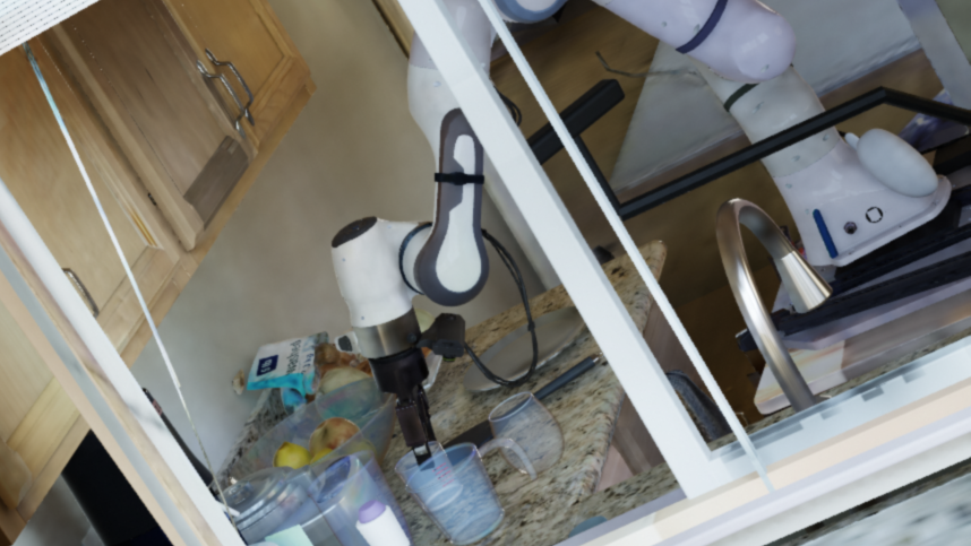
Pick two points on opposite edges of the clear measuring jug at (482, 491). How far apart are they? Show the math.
Real span ≈ 12.4 cm
Edges: (446, 448), (504, 517)
Apparent span = √((504 - 446)² + (517 - 448)²) = 90 px
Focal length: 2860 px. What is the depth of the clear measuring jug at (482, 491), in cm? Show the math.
Depth = focal length × real span / apparent span = 2860 × 12.4 / 90 = 394.0 cm
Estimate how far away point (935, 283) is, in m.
3.80
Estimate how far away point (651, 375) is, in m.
2.84
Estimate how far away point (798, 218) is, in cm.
401.0
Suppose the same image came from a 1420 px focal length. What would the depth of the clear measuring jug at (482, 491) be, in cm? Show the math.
Depth = focal length × real span / apparent span = 1420 × 12.4 / 90 = 195.6 cm
